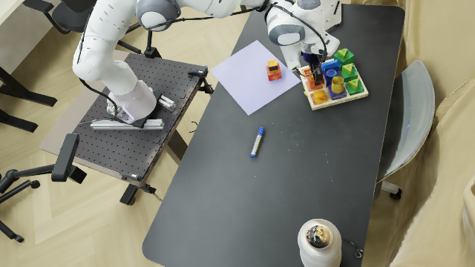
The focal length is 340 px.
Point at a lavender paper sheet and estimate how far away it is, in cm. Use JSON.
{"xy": [248, 70], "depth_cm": 146.8}
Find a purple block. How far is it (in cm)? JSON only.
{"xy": [344, 94], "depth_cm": 125.3}
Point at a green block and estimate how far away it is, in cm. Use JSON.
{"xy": [360, 88], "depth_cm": 126.3}
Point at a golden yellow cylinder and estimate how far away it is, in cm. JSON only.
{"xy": [335, 87], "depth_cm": 122.8}
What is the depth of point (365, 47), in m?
1.393
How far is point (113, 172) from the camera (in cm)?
134.4
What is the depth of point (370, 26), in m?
1.447
